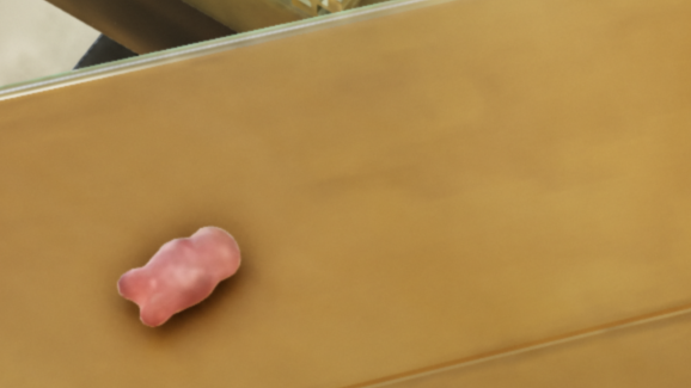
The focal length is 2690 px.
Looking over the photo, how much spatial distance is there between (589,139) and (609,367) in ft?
0.165

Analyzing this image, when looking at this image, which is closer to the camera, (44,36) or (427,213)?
(427,213)

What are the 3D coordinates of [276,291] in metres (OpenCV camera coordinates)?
(-0.014, 0.019, 0.534)

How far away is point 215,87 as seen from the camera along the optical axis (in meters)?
0.554

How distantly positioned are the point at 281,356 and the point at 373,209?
3.7cm

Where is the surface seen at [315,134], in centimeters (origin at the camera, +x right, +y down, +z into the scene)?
(-0.6, -1.2, 54.9)

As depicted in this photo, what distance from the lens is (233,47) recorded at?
558 mm

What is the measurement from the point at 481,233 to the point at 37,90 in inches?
3.78

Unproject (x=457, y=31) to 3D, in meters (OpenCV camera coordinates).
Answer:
(0.023, -0.034, 0.560)

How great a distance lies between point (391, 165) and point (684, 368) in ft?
0.237

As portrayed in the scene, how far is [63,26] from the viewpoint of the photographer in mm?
1578

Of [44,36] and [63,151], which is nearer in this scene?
[63,151]

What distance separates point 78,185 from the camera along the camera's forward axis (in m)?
0.543

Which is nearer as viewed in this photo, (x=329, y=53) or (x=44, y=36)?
(x=329, y=53)

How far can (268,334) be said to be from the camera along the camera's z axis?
20.85 inches

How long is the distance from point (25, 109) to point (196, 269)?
0.055 metres

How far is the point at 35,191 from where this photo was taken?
0.543m

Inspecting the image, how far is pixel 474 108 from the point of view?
0.553 meters

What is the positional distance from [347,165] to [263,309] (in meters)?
0.036

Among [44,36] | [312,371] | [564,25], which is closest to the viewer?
[312,371]

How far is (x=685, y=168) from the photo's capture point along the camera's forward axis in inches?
21.54

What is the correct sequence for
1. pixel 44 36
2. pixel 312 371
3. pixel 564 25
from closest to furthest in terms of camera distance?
1. pixel 312 371
2. pixel 564 25
3. pixel 44 36

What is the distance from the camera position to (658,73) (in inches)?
21.92
